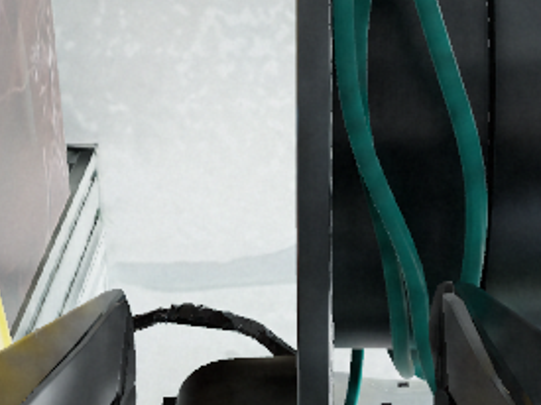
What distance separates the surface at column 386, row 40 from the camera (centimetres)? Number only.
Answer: 18.6
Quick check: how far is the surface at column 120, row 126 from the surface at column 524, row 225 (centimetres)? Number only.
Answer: 72.2
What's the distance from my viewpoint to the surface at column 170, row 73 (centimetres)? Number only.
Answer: 87.9
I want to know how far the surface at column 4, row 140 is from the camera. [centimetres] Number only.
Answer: 66.0
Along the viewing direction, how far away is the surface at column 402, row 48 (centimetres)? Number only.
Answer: 18.6
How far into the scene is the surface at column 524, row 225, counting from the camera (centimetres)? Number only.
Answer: 19.0
